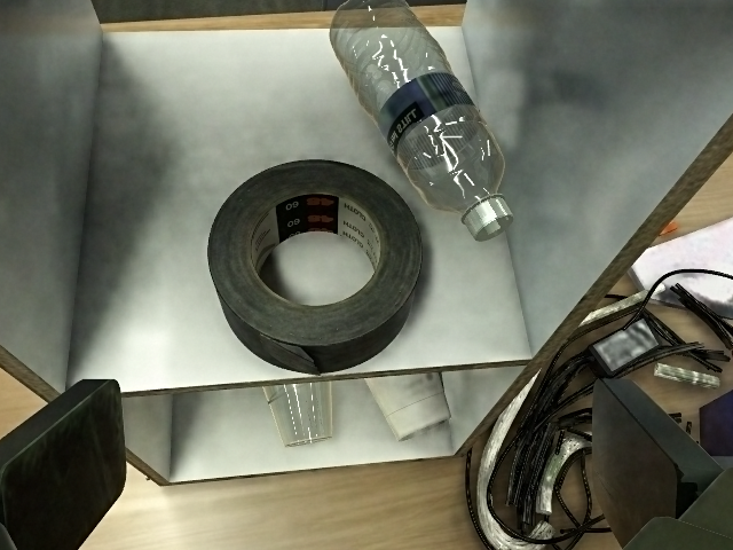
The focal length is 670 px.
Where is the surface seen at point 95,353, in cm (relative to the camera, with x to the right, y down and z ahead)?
(-16.5, 4.8, 41.4)

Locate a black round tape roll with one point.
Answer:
[262,205]

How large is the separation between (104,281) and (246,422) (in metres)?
0.30

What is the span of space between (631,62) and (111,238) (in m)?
0.34

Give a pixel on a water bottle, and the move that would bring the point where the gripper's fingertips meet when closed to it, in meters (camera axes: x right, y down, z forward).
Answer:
(447, 175), offset (0.052, -0.089, 0.285)

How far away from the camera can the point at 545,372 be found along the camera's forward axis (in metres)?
0.74

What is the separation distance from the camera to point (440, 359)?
0.42 m

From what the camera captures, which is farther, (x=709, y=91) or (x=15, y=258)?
(x=15, y=258)

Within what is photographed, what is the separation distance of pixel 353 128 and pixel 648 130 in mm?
271

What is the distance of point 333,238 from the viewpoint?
458 millimetres

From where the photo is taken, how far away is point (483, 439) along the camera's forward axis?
28.23 inches

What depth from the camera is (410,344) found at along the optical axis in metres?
0.43

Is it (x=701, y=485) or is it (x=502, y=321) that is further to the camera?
(x=502, y=321)

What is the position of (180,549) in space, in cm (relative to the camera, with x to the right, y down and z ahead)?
(-18.0, 26.6, 65.5)

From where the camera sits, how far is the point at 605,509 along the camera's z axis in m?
0.11

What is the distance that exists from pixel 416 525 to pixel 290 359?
36.5cm

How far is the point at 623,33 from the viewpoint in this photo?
28.1 cm

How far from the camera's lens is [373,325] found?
14.87 inches

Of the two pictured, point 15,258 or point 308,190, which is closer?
point 15,258
